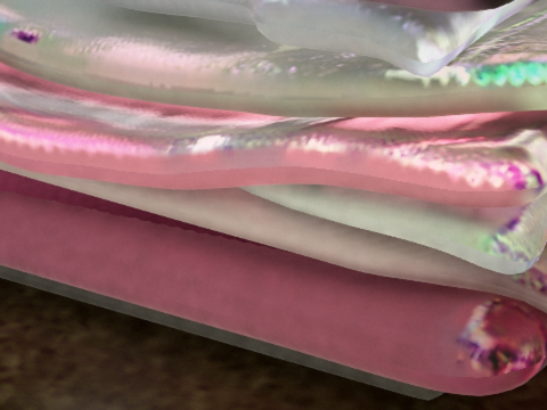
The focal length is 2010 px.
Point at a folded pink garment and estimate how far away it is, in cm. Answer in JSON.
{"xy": [253, 278], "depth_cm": 41.6}
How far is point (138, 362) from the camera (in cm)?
45.8
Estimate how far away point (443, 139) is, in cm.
37.7
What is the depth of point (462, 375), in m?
0.39
